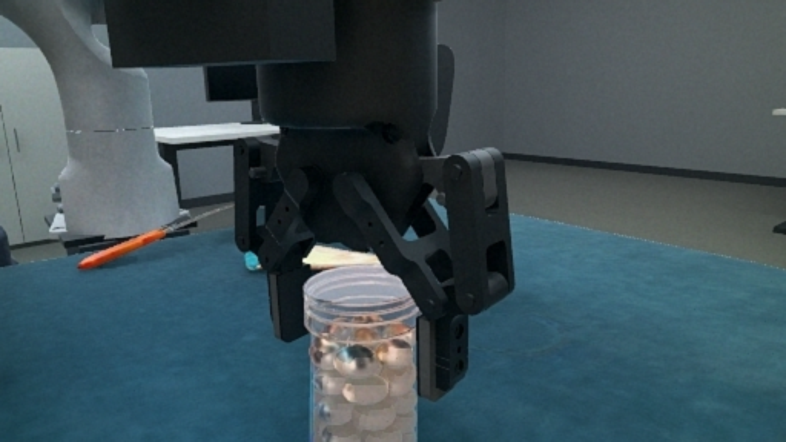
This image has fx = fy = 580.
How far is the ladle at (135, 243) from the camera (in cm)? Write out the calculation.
Physical size ≈ 19.1 cm
Opposite edges: (76, 268), (230, 204)
Size in pixels = √((230 - 76)² + (268 - 204)²) = 167 px
Depth = focal length · physical size / size in pixels = 580 · 19.1 / 167 = 66.3 cm
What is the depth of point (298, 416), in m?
0.346
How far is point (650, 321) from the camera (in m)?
0.468
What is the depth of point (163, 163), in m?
0.831
